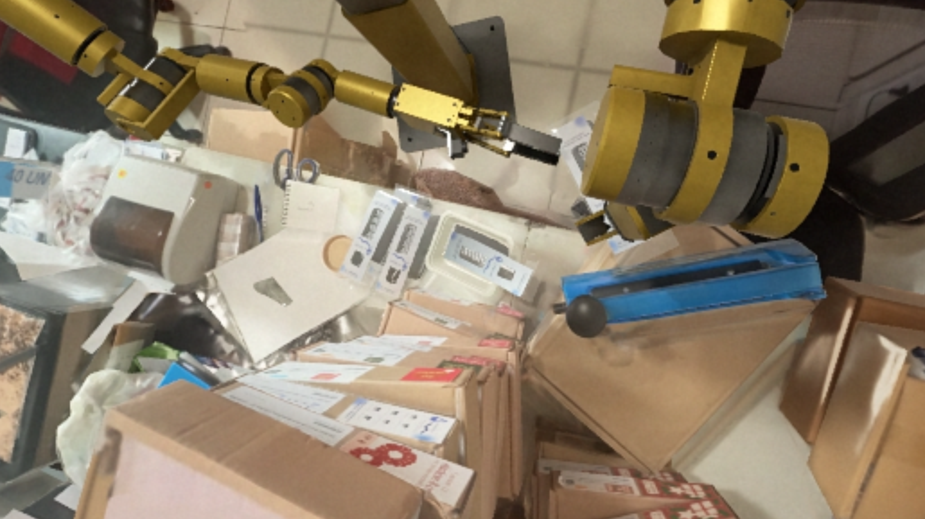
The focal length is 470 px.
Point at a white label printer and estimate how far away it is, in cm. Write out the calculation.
Pixel: (133, 216)
Edge pixels: (142, 281), (174, 163)
Size in pixels = √((174 - 142)² + (281 - 163)²) = 122 px
True size ≈ 23.8 cm
Depth = focal length · true size / size in pixels = 470 · 23.8 / 122 = 91.7 cm
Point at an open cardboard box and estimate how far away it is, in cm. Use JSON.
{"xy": [909, 399], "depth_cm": 56.0}
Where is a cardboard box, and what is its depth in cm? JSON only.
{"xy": [512, 473], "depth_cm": 65.2}
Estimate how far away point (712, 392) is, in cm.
68.8
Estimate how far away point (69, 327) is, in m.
0.905
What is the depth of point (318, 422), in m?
0.375
